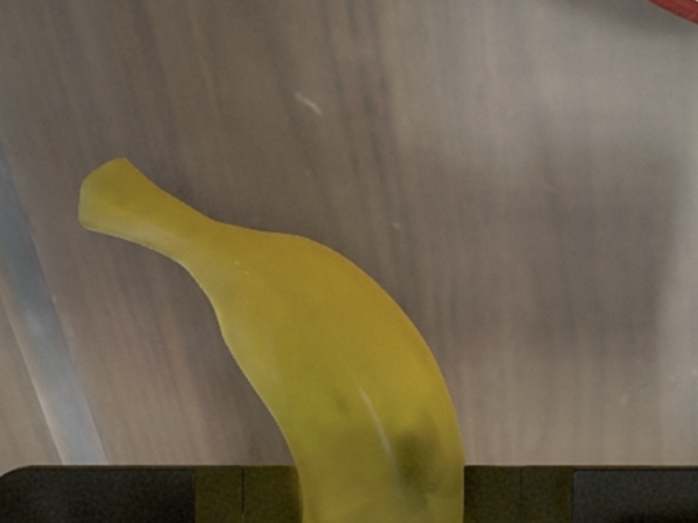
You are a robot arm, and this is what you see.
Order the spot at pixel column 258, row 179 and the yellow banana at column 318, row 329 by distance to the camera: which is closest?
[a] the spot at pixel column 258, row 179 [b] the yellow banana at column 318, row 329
[b]
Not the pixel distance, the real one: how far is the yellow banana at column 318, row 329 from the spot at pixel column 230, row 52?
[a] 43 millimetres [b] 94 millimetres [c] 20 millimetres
[b]
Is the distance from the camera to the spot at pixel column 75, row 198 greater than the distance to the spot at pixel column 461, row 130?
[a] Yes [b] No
[a]
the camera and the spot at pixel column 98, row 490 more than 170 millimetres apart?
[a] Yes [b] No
[b]
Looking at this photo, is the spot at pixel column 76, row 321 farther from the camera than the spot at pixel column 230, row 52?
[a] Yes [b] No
[a]
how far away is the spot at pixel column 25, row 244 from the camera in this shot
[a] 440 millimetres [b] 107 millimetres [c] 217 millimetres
[c]
